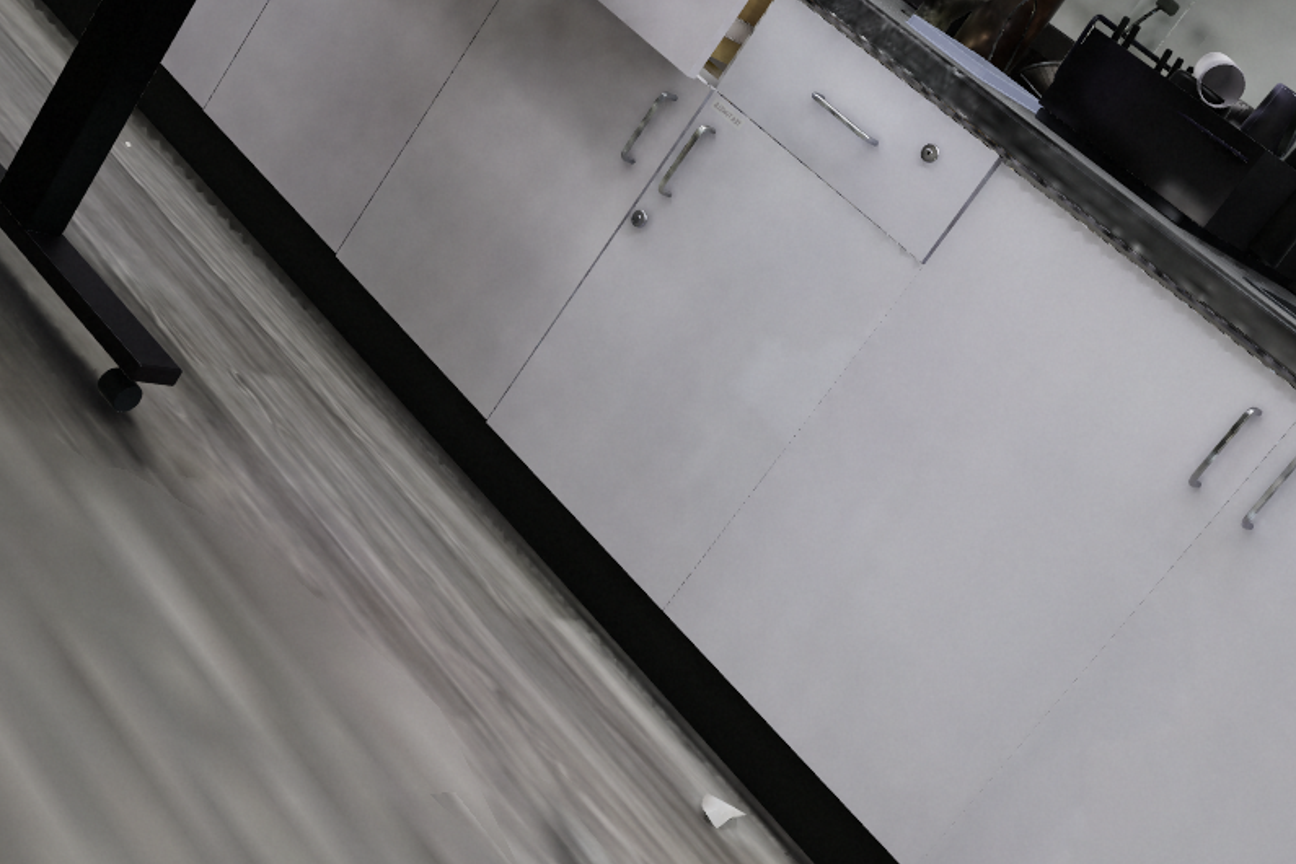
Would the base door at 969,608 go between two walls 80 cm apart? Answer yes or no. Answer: Yes.
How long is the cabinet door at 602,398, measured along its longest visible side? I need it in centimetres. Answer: 56 cm.
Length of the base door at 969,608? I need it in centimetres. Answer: 71 cm.
